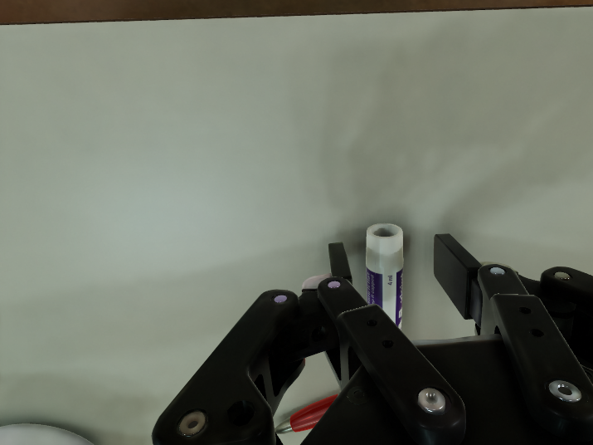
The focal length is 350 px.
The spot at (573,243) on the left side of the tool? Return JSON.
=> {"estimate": false}
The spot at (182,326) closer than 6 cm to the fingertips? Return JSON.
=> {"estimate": false}
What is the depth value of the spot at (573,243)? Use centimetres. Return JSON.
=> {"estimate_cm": 18.2}
